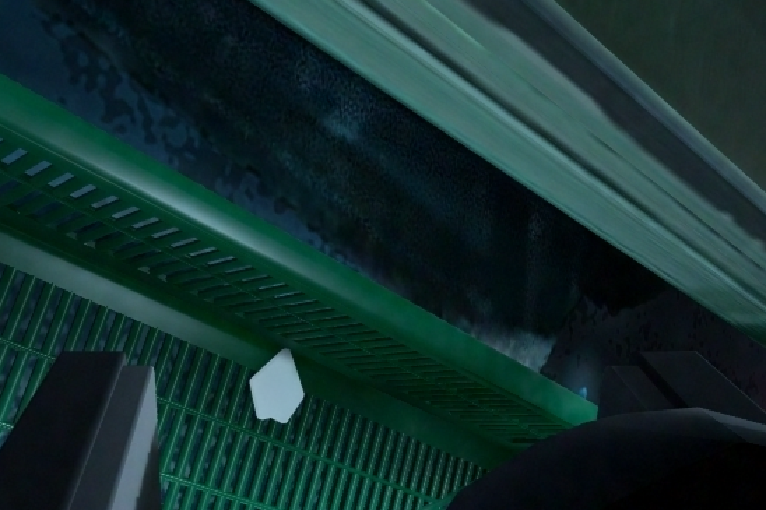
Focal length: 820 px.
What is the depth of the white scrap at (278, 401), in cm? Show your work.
Actual span ≈ 2.4 cm
Endpoints: (267, 363), (285, 423)
Span in pixels = √((285 - 267)² + (423 - 363)²) = 63 px
Depth = focal length · actual span / span in pixels = 820 · 2.4 / 63 = 31.2 cm
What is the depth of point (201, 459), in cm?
28.8
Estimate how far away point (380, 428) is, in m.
0.339
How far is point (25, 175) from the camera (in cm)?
22.0
